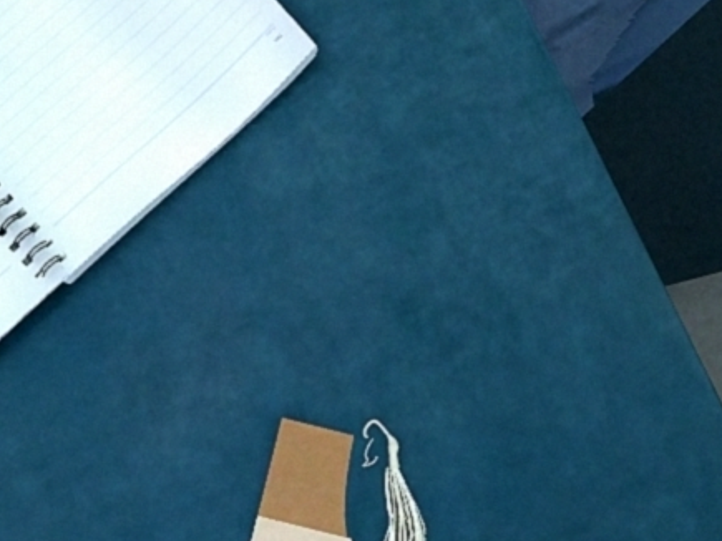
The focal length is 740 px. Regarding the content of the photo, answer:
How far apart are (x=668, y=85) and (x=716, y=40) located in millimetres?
53

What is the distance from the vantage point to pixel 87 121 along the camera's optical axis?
1.022 feet

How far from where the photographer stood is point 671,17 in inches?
24.61

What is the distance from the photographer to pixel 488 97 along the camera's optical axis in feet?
1.121

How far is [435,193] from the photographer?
0.333 metres

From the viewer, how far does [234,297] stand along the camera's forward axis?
12.49 inches

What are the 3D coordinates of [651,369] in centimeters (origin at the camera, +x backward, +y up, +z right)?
(-33.0, -4.3, 12.2)

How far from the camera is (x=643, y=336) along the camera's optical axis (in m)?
0.332

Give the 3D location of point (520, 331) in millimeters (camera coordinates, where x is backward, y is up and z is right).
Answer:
(-327, -26, 67)

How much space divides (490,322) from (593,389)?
0.169 feet

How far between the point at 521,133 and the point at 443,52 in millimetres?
50

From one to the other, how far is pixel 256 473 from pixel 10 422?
0.108m

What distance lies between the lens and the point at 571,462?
0.320 m

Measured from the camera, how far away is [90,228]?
1.000ft

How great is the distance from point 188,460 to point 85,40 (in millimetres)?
187

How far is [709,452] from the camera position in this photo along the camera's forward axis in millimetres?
327

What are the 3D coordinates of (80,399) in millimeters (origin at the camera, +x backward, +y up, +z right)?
(-304, -55, -120)

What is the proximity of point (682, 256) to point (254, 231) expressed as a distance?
13.02 inches
